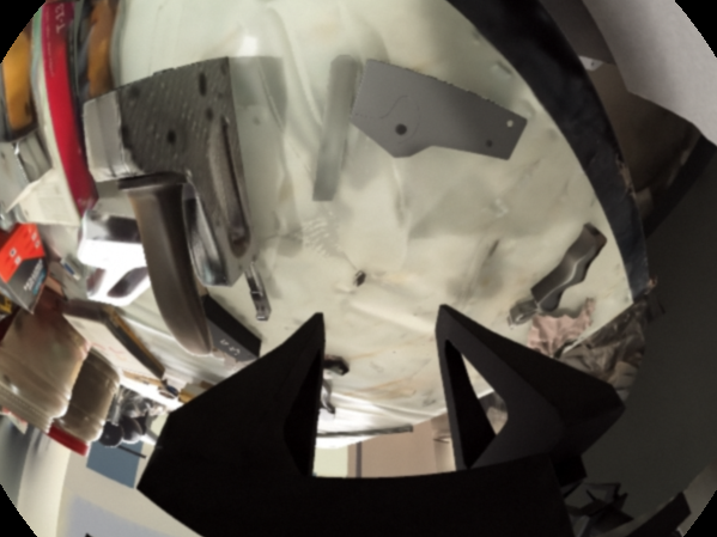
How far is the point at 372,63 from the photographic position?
0.112 m

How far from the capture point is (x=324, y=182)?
0.595 feet

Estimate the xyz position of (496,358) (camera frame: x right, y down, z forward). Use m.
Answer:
(0.034, 0.022, 0.062)

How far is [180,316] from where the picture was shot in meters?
0.124

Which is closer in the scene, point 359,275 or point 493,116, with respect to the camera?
point 493,116

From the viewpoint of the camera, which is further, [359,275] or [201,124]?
[359,275]

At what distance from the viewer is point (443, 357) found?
0.335 feet

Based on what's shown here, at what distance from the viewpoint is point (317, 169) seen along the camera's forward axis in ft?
0.573

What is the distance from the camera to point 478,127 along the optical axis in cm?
13.3

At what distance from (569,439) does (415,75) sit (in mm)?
149

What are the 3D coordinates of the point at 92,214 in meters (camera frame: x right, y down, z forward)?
(-0.171, -0.036, 0.127)

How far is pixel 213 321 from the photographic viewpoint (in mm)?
251

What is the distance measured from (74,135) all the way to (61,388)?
0.386 m

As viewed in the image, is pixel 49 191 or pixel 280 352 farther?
pixel 49 191

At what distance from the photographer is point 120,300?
0.233 m

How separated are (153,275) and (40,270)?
336 millimetres

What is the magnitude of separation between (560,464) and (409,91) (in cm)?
15.5
